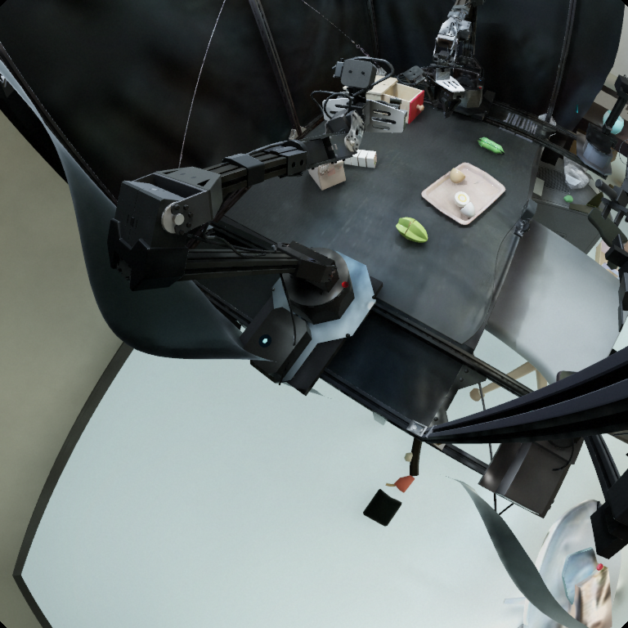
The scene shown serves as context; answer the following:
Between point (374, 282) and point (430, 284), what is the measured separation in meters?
0.125

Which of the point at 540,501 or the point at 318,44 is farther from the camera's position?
the point at 318,44

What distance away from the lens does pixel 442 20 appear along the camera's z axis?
0.673m

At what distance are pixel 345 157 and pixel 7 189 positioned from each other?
130.1 cm

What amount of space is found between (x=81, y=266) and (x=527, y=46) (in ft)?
6.746

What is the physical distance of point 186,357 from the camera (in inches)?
12.33

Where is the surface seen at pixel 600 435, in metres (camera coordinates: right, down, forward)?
(0.375, 0.159, 0.246)

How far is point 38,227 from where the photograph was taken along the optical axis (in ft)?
2.861

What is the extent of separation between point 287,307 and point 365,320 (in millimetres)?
160

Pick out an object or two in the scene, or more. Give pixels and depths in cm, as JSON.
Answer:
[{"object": "plastic bag", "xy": [574, 168], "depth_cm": 85.2}]

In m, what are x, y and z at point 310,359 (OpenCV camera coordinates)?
(-0.007, 0.085, 0.563)

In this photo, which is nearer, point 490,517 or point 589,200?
point 490,517

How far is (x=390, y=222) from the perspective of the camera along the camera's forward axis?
691 mm

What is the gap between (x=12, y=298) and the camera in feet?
2.854

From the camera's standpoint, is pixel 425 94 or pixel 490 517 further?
pixel 425 94

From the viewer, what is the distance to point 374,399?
0.519 metres

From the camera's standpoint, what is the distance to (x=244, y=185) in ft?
0.930

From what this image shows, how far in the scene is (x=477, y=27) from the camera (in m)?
0.649
